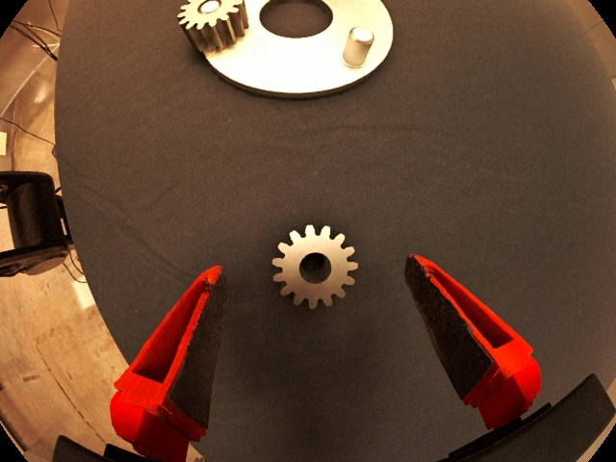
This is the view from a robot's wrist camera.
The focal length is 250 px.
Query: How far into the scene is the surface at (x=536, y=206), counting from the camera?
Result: About 15 centimeters.
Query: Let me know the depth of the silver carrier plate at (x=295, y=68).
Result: About 13 centimeters.
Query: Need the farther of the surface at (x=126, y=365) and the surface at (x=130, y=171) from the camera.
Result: The surface at (x=126, y=365).
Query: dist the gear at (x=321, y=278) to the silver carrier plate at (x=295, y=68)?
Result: About 12 centimeters.
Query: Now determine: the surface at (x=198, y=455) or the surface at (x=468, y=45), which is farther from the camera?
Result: The surface at (x=198, y=455).
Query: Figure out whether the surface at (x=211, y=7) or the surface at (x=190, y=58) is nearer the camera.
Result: The surface at (x=211, y=7).
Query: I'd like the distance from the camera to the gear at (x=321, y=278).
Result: About 12 centimeters.
